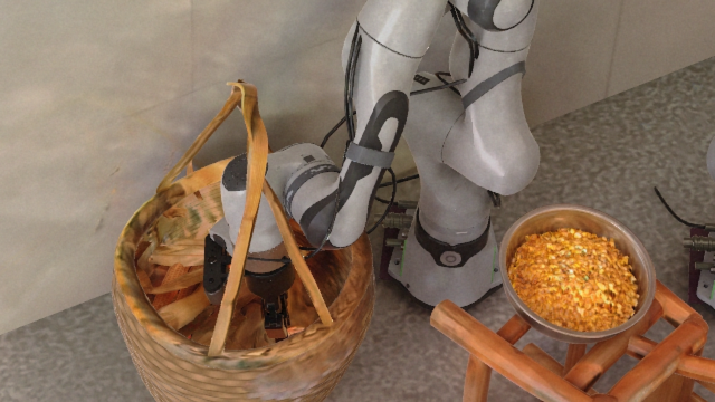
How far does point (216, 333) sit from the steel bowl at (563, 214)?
0.53 m.
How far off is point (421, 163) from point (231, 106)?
0.39 m.
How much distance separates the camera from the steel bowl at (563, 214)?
3.89 m.
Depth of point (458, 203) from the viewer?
4.11 m.
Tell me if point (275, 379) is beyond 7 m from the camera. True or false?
False.
